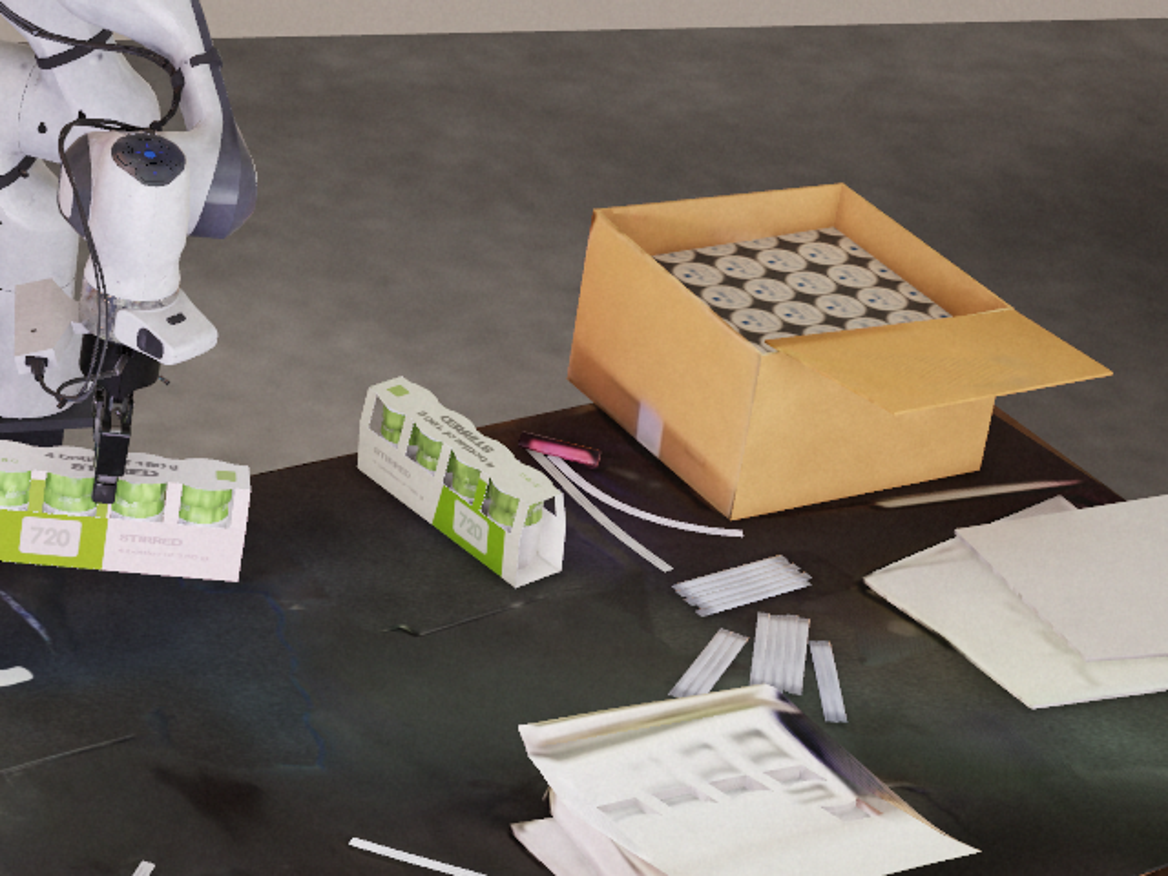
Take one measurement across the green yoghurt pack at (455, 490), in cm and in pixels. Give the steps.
Actual size ≈ 11.4 cm
Edges: (431, 523), (494, 440)
Size in pixels = √((494 - 431)² + (523 - 440)²) = 104 px
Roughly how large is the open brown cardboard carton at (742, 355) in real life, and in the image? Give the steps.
Actual size ≈ 53.2 cm
Edges: (567, 374), (1039, 324)
Size in pixels = √((1039 - 567)² + (374 - 324)²) = 475 px
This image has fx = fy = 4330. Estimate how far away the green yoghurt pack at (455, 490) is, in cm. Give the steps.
Depth = focal length · actual size / size in pixels = 4330 · 11.4 / 104 = 474.6 cm
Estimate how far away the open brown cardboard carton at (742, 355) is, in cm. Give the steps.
Depth = focal length · actual size / size in pixels = 4330 · 53.2 / 475 = 485.0 cm
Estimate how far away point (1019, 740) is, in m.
4.29
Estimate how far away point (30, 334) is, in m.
3.94
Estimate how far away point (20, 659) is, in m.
4.16
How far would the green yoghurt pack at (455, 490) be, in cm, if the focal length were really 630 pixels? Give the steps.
Depth = focal length · actual size / size in pixels = 630 · 11.4 / 104 = 69.1 cm
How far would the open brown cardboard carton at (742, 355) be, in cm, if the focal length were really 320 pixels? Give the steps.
Depth = focal length · actual size / size in pixels = 320 · 53.2 / 475 = 35.8 cm
